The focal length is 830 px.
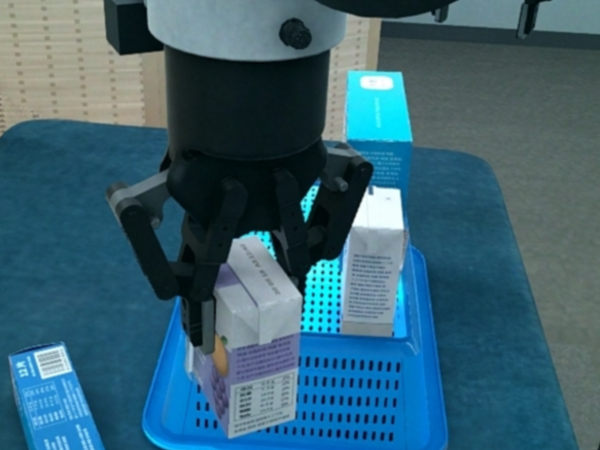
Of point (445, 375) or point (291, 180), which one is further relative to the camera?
point (445, 375)

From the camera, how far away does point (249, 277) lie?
432 millimetres

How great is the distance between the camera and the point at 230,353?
16.63 inches

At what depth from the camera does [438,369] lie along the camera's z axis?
79.5 centimetres

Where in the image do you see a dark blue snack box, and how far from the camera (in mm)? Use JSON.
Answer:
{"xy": [45, 400], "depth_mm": 678}

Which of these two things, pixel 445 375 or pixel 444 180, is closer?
pixel 445 375

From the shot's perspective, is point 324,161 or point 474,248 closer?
point 324,161

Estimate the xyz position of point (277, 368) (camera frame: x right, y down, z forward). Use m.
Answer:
(-0.012, 0.076, 0.439)

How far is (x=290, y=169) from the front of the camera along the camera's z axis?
40.7 centimetres

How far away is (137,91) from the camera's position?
1617 mm

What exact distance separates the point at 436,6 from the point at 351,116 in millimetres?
503

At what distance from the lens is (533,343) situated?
849 mm

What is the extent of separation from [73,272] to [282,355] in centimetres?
54.2

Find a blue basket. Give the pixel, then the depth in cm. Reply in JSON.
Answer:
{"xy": [180, 399], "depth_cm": 69.9}

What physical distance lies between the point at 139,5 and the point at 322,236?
0.494ft

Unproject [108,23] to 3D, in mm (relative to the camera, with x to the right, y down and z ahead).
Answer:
(-95, -100, 414)

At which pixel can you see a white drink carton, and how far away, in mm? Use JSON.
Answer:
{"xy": [385, 236], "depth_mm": 628}

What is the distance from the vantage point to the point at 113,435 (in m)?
0.717

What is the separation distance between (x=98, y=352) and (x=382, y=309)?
0.304m

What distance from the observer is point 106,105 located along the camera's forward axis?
162.1 centimetres
